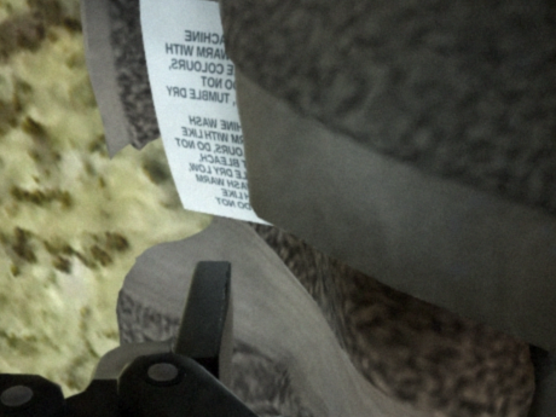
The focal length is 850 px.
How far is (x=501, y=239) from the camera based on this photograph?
0.112 m

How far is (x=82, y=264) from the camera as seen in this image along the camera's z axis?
9.24 inches

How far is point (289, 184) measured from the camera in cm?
11.5

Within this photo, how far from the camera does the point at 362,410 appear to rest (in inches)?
5.98

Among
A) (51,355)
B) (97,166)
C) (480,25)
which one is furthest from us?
(51,355)

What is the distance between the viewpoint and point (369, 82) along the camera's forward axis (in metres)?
0.106

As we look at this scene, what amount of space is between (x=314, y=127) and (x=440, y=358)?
48 mm

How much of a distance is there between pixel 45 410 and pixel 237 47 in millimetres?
55

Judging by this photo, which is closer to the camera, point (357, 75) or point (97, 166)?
point (357, 75)

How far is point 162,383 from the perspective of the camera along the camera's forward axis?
112mm

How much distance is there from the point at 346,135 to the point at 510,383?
0.057m

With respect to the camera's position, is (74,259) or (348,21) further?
(74,259)

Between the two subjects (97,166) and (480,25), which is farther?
(97,166)

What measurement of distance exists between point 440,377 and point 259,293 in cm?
7.6

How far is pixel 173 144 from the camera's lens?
0.176 m

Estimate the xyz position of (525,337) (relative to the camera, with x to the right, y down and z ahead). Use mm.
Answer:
(31, 16, 110)

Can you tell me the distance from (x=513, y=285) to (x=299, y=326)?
8.7 cm

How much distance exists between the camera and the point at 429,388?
0.452 feet

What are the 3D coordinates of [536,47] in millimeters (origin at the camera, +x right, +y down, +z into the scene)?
(31, -19, 103)

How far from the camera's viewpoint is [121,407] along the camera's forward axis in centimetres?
11.3

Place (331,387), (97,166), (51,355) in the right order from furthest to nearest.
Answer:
(51,355)
(97,166)
(331,387)

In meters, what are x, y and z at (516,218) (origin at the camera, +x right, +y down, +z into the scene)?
(0.031, 0.001, 0.112)

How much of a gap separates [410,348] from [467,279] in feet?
0.095
